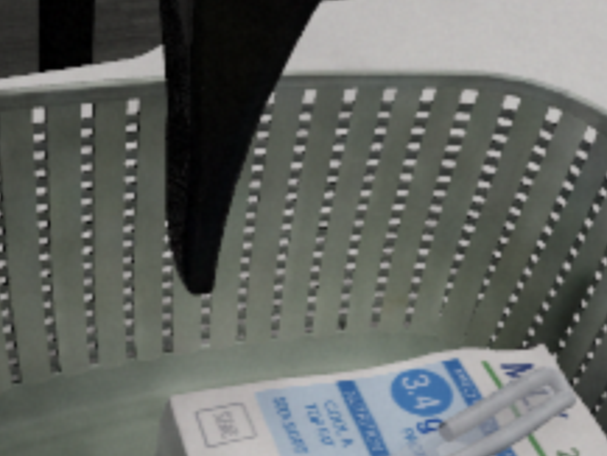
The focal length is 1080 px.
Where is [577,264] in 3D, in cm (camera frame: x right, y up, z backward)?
(7.6, -1.0, -29.6)

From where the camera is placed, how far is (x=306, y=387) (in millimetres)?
263

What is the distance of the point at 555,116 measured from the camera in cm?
47.5

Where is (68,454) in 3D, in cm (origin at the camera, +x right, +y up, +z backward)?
(-6.1, -6.0, -28.3)

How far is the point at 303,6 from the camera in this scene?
0.177m

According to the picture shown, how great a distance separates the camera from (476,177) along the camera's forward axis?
306 millimetres

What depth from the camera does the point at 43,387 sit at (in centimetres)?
29.2

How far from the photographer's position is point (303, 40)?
49.2 centimetres

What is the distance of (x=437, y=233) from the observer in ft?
1.037

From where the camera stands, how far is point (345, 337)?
32.6 cm

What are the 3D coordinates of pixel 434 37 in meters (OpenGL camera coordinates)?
(0.063, 0.089, -0.516)

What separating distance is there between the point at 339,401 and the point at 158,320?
0.065 m

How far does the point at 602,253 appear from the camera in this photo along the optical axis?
0.944ft
